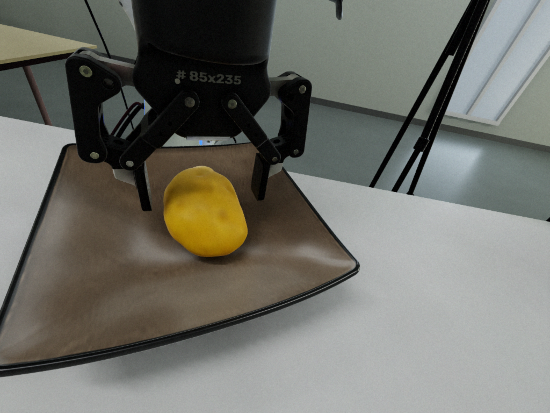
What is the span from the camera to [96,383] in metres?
0.159

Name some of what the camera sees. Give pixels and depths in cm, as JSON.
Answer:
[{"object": "tripod", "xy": [470, 20], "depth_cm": 68.3}]

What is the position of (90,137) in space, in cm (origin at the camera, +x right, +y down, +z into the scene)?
(-10.7, -4.0, 14.7)

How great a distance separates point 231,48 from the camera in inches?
4.89

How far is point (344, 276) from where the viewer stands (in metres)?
0.177

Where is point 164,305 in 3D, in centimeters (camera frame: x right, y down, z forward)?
(-7.0, 6.2, 16.1)

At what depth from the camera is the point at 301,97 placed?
179 mm

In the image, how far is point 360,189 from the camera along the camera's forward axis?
0.399 m

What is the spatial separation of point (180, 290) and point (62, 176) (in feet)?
0.482

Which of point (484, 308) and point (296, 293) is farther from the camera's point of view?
point (484, 308)

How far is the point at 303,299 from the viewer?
0.538 feet

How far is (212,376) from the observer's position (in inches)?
6.80

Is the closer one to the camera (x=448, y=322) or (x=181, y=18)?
(x=181, y=18)

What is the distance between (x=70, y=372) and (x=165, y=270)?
79 millimetres

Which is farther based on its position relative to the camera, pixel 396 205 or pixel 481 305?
pixel 396 205

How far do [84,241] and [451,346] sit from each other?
31.0 centimetres

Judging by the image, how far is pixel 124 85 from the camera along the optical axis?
145 millimetres

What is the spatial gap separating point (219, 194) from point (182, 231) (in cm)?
4.0
